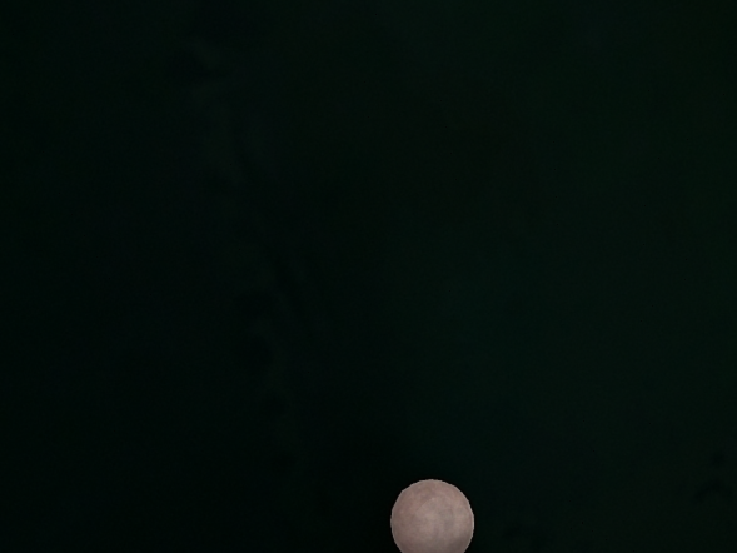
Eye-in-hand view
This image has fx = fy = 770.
how far away is the point at (120, 292) from the camera in this shot 6.8 in
How far into the scene is the point at (665, 128), counting from the camera? 8.3 in
The point at (655, 61) or the point at (233, 106), which one's closer? The point at (233, 106)
Need depth of the point at (563, 433) from the camera. 7.8 in
What is the depth value of the point at (464, 114)? 7.7 in
What's the distance to the point at (391, 123) from the camera position? 7.5 in
